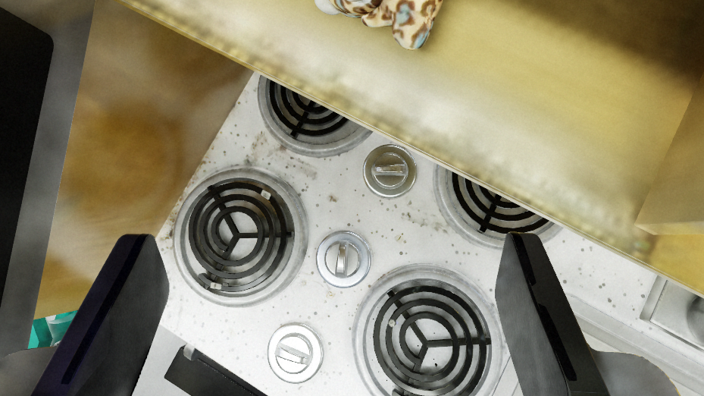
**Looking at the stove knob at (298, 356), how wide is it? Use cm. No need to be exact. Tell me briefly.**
Width-wise, the stove knob at (298, 356) comes in at 3 centimeters.

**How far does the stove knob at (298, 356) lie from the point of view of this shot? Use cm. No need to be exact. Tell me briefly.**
The camera sees the stove knob at (298, 356) at a depth of 42 centimeters.

